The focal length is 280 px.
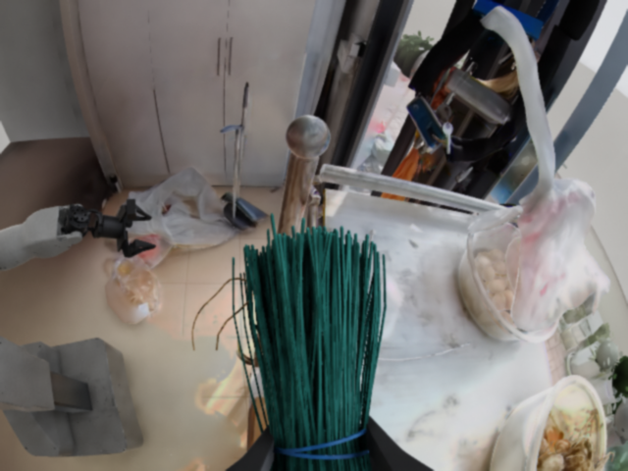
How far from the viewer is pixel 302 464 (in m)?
0.07

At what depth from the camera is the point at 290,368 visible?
8.9 centimetres

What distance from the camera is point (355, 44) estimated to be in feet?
3.32

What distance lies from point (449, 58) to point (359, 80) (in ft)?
3.34

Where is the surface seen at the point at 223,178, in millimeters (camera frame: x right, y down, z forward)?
(-614, -388, 1765)

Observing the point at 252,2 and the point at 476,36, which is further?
the point at 252,2

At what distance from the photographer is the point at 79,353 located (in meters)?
0.80

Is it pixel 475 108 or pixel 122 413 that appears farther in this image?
pixel 122 413

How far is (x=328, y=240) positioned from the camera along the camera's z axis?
10.6cm

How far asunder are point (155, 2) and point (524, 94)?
57.15 inches

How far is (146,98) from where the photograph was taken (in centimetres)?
118.1

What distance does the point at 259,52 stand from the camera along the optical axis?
1120 mm

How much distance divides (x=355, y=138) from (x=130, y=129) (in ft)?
4.32

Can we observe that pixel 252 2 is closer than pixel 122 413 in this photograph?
No

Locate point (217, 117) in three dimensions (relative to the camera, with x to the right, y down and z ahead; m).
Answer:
(-0.544, -0.665, 1.385)

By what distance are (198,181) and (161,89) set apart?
0.62m

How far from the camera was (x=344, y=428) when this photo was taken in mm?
80

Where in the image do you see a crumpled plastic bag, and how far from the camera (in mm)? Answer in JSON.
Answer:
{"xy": [547, 275], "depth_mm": 162}
